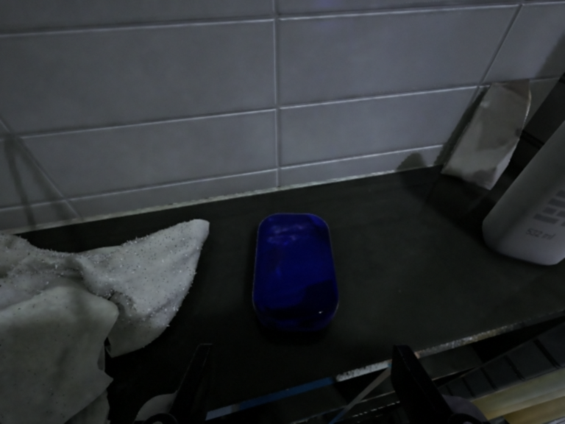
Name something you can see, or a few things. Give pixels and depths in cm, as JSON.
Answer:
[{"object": "blue soap box lid", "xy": [304, 271], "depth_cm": 23.1}, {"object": "small packet", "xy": [510, 99], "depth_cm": 29.7}]

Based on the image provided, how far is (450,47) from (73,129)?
357mm

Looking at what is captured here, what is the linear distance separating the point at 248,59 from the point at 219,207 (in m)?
0.162

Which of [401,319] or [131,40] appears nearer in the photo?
[131,40]

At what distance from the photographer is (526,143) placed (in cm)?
37.3

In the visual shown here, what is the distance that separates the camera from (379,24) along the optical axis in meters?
0.236

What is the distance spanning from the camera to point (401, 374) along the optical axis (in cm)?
12.2

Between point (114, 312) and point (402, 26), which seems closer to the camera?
point (114, 312)

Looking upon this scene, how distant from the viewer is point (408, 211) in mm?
325

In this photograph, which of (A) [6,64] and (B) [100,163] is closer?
(A) [6,64]

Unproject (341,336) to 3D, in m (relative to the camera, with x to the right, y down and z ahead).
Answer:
(0.049, 0.103, 0.228)

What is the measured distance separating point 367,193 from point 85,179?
0.312 metres

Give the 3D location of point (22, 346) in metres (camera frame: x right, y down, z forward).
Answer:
(-0.141, 0.073, 0.149)

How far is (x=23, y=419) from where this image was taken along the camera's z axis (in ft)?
0.514

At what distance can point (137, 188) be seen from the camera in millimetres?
301

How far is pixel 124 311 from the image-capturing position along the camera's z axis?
0.202 metres

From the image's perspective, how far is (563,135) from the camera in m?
0.214

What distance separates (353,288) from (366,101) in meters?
0.190
